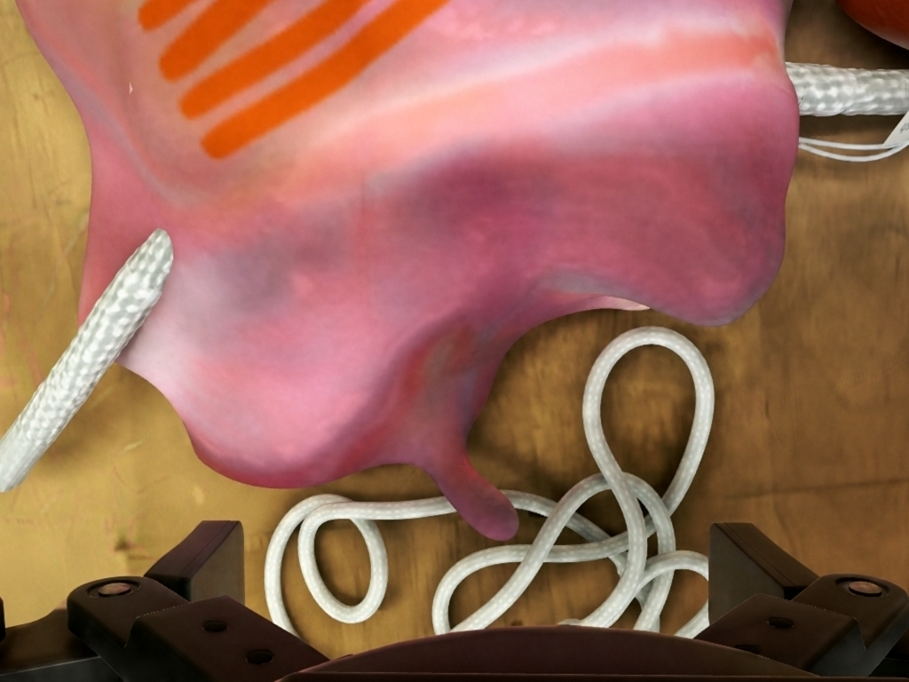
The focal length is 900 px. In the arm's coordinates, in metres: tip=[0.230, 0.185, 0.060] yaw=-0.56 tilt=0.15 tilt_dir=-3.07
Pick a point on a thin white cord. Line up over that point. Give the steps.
Thin white cord: pixel (652, 592)
Going straight down, the gripper lands at: (511, 405)
Error right in the picture ≈ 0.048 m
Error up in the picture ≈ -0.058 m
Picture right, in the arm's axes = (cos(yaw), sin(yaw)) = (cos(-0.56), sin(-0.56)) = (0.847, -0.531)
Picture up, in the arm's axes = (-sin(yaw), cos(yaw)) = (0.531, 0.847)
Move = error right × picture right + error up × picture up = 0.048 × (0.847, -0.531) + (-0.058) × (0.531, 0.847) = (0.010, -0.075) m
Goal = tip + move = (0.230, 0.185) + (0.010, -0.075) = (0.240, 0.110) m
Distance to move = √(0.010² + (-0.075)²) = 0.076 m
Lined up before moving (within 0.02 m)? 0.076 ≥ 0.02, so no
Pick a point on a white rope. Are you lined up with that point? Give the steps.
White rope: pixel (90, 361)
Going straight down, the gripper lands at: (511, 405)
Error right in the picture ≈ -0.122 m
Error up in the picture ≈ 0.021 m
Picture right, in the arm's axes = (cos(yaw), sin(yaw)) = (cos(-0.56), sin(-0.56)) = (0.847, -0.531)
Picture up, in the arm's axes = (-sin(yaw), cos(yaw)) = (0.531, 0.847)
Move = error right × picture right + error up × picture up = -0.122 × (0.847, -0.531) + 0.021 × (0.531, 0.847) = (-0.092, 0.083) m
Goal = tip + move = (0.230, 0.185) + (-0.092, 0.083) = (0.138, 0.268) m
Distance to move = √((-0.092)² + 0.083²) = 0.124 m
Lined up (within 0.02 m)? 0.124 ≥ 0.02, so no
